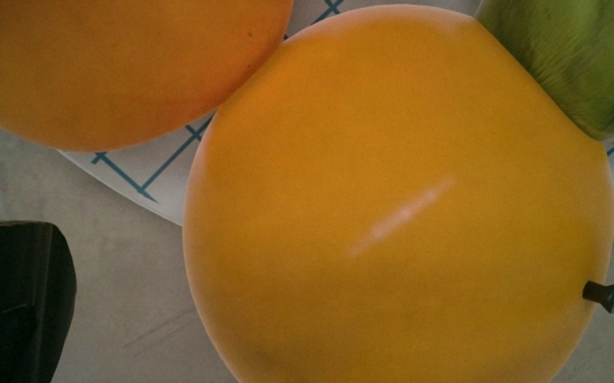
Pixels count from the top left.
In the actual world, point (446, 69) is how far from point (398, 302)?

31 millimetres.

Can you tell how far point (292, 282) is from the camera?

66 millimetres.

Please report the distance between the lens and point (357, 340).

64 millimetres.

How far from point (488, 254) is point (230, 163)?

36 millimetres.

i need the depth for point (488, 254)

62 millimetres.

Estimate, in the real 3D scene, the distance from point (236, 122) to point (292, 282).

26 millimetres.

